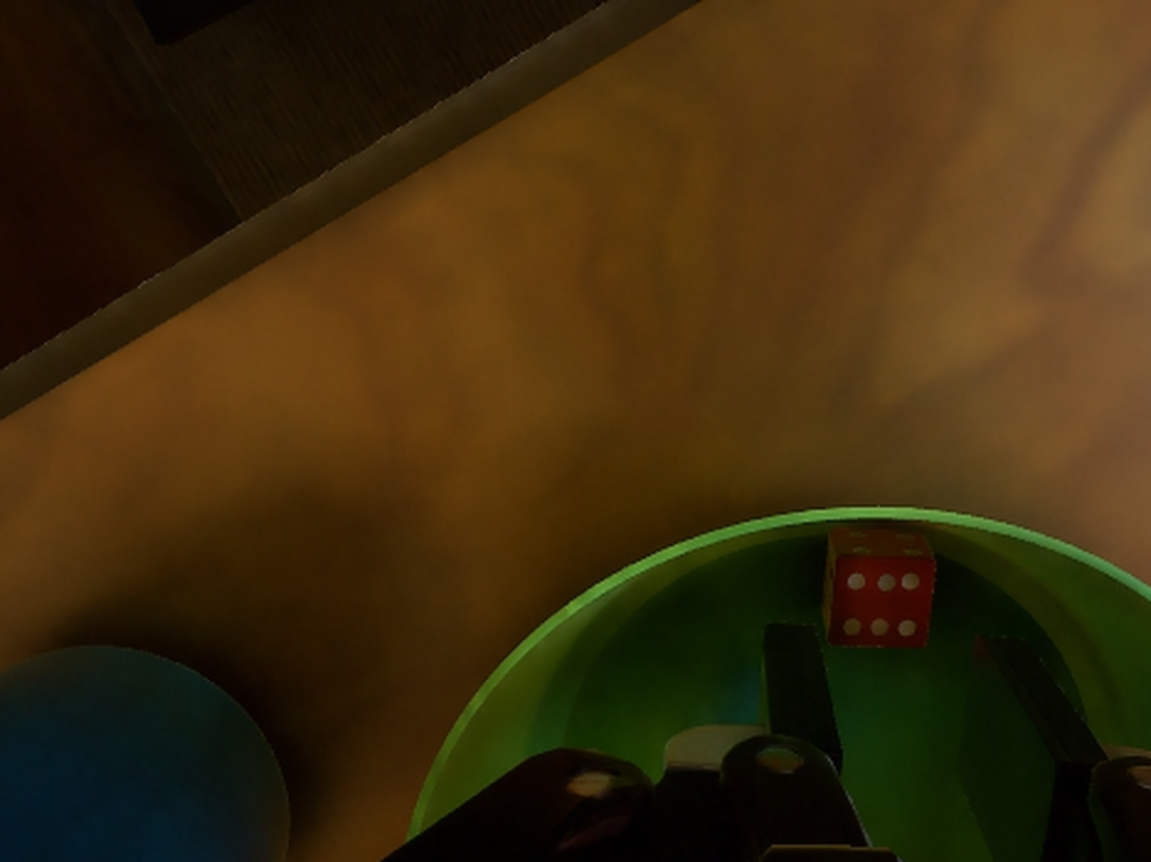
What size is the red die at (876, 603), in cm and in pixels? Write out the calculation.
Real size ≈ 1.9 cm
Edge pixels: (872, 647), (884, 529)
Size in the image = √((884 − 872)² + (647 − 529)²) = 119 px
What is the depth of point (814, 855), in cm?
10.0
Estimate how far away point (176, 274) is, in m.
0.229
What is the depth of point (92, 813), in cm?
14.7
